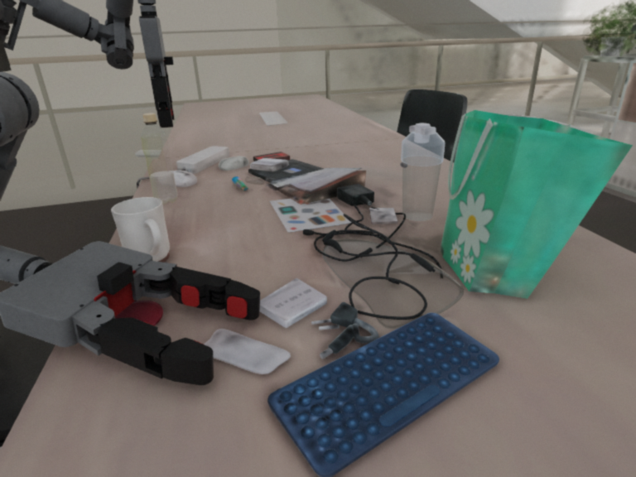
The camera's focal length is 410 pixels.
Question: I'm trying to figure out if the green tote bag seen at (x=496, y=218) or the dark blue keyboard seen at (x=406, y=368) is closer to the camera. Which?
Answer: The dark blue keyboard.

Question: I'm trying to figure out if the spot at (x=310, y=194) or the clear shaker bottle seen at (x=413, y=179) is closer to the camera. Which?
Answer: The clear shaker bottle seen at (x=413, y=179).

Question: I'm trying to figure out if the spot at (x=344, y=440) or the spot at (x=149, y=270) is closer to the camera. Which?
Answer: The spot at (x=344, y=440).

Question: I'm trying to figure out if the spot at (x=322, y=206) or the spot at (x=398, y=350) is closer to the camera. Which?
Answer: The spot at (x=398, y=350).

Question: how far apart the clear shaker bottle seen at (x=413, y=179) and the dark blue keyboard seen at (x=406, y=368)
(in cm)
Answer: 48.0 centimeters.

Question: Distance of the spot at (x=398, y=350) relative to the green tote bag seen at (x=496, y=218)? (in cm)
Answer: 24.6 centimeters.

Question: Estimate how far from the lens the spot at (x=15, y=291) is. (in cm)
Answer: 53.5 centimeters.

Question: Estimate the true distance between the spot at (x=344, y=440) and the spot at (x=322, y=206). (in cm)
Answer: 66.4 centimeters.

